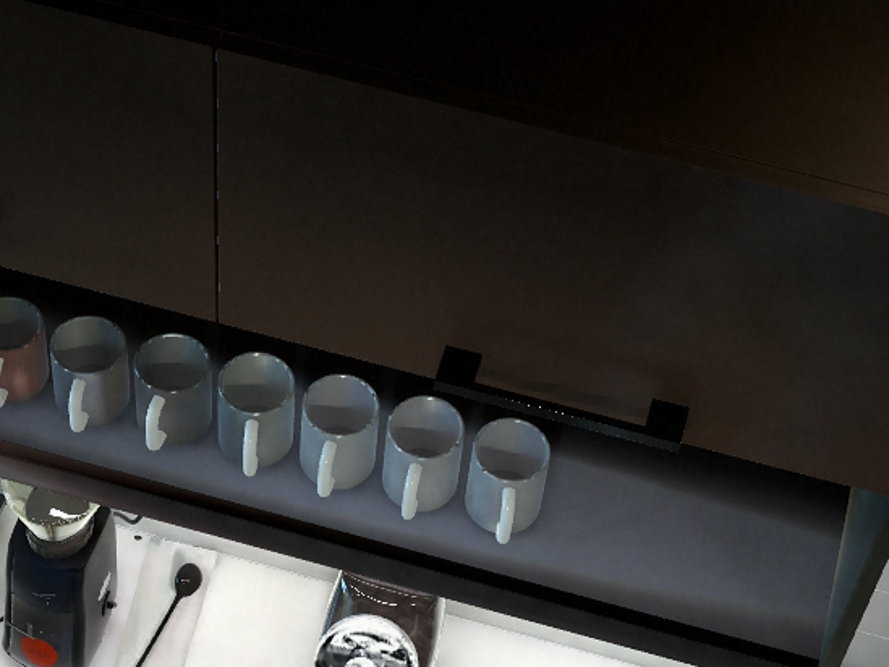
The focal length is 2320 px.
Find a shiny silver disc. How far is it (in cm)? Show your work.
Pixel: (350, 656)
Endpoints: (314, 665), (417, 665)
Apparent size = 417 − 314 = 103 px
Physical size ≈ 13.0 cm
Distance from the camera = focal length × physical size / apparent size = 2320 × 13.0 / 103 = 292.8 cm
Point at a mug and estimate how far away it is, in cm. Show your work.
Pixel: (504, 486)
Endpoints: (495, 532), (517, 419)
Apparent size = √((517 − 495)² + (532 − 419)²) = 115 px
Physical size ≈ 12.4 cm
Distance from the camera = focal length × physical size / apparent size = 2320 × 12.4 / 115 = 250.2 cm
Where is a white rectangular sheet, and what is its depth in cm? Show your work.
Pixel: (140, 627)
Endpoints: (129, 607), (196, 626)
Apparent size = √((196 − 129)² + (626 − 607)²) = 70 px
Physical size ≈ 9.4 cm
Distance from the camera = focal length × physical size / apparent size = 2320 × 9.4 / 70 = 311.5 cm
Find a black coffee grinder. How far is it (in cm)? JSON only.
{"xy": [41, 596], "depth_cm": 289.3}
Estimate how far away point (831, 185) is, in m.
1.802
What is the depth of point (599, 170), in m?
1.837
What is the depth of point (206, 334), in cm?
255.3
